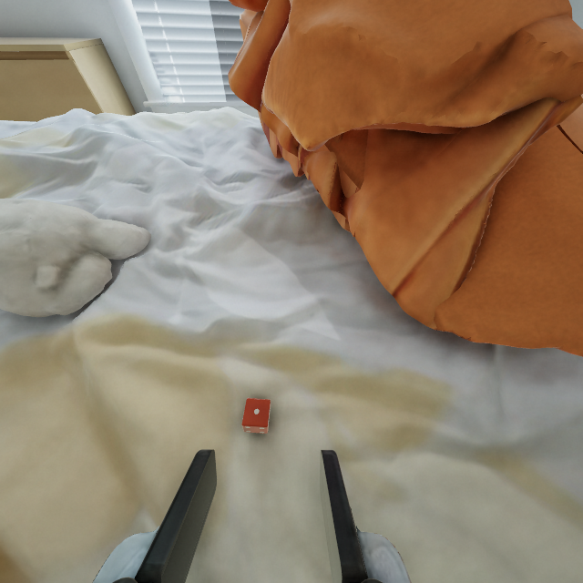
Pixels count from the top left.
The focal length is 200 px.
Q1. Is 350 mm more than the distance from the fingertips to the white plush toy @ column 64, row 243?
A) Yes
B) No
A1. A

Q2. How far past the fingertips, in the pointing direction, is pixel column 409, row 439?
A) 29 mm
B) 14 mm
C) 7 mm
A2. A

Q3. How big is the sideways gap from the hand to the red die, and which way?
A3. Left 9 mm.

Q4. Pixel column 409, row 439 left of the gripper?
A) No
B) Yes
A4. A

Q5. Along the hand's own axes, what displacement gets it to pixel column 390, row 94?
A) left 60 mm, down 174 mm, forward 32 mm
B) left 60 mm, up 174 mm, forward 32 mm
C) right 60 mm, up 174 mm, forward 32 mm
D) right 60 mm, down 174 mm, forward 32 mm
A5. C

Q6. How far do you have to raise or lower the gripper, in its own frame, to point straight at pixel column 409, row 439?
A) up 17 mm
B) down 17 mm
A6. B

